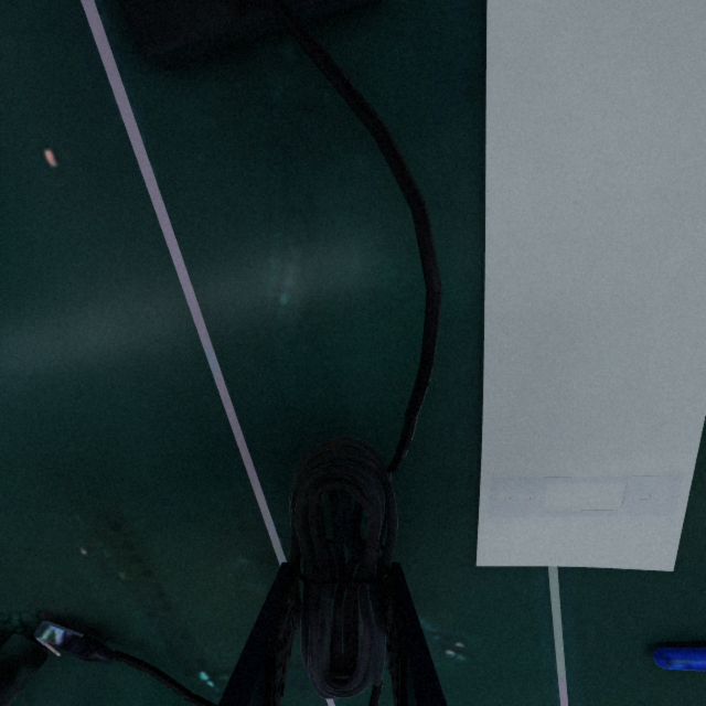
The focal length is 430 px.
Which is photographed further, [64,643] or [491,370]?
[64,643]

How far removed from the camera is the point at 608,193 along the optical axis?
0.501ft

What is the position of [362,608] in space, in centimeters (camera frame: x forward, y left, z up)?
(16.6, -0.4, -9.8)

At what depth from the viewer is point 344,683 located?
0.181 metres

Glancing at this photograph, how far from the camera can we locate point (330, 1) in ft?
0.405

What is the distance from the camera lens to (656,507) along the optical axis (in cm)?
19.6

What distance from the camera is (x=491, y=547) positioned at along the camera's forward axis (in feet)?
0.672

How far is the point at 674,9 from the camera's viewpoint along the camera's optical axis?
135mm

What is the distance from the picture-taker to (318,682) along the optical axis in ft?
0.584

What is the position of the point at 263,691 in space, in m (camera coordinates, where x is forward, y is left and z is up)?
(0.119, 0.025, -0.093)

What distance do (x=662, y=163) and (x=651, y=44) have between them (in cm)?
3.7

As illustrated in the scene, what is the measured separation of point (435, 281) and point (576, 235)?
0.085 meters

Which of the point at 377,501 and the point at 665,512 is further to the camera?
the point at 665,512

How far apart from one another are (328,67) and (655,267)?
0.137 meters

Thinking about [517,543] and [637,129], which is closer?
[637,129]

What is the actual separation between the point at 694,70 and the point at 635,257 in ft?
0.197

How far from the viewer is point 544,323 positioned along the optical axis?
0.169 metres

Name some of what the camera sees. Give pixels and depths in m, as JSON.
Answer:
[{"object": "black cable", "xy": [316, 51], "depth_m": 0.102}, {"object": "white rectangular sheet", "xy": [652, 509], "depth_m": 0.197}]
